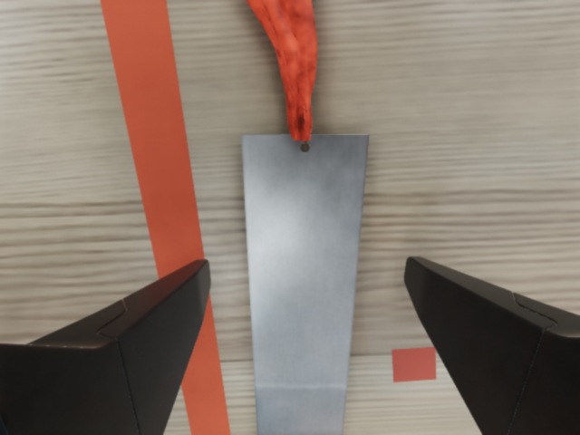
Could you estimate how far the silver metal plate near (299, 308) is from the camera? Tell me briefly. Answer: About 127mm.
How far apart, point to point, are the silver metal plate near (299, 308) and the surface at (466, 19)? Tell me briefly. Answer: Looks like 118mm.
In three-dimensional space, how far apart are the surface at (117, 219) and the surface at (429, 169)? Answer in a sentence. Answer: I'd say 119mm.
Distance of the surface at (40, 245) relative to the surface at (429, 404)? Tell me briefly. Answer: Approximately 190mm.
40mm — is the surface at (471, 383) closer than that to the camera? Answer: no
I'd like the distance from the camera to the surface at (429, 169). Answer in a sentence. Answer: It's about 111mm away.
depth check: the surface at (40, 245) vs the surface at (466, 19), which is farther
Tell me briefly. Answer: Probably the surface at (40, 245).
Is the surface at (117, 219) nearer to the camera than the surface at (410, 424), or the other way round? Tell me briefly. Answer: The surface at (117, 219).
